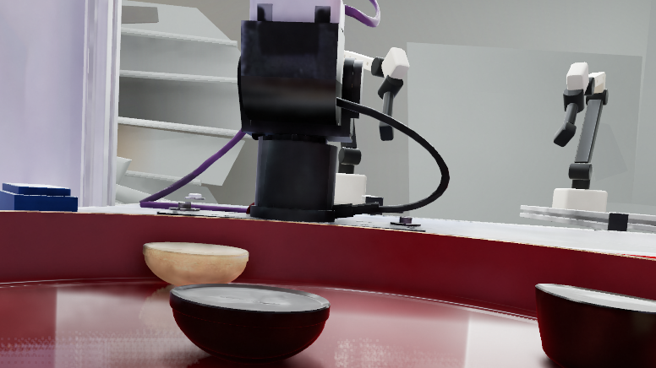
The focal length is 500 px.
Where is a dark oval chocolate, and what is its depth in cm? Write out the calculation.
Location: (256, 333)
Edges: (174, 318), (322, 330)
Size in the image = √((322 - 174)² + (330 - 318)²) = 148 px
Actual size ≈ 3.3 cm
Depth = focal length × actual size / size in the image = 500 × 3.3 / 148 = 11.1 cm
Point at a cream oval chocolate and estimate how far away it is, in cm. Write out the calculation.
Location: (162, 262)
Edges: (146, 264), (245, 264)
Size in the image = 245 - 146 = 99 px
Actual size ≈ 3.7 cm
Depth = focal length × actual size / size in the image = 500 × 3.7 / 99 = 18.7 cm
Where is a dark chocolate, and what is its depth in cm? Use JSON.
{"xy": [641, 340], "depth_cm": 10.8}
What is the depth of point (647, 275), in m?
0.153
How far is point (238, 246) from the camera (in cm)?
20.7
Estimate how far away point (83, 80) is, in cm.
65.5
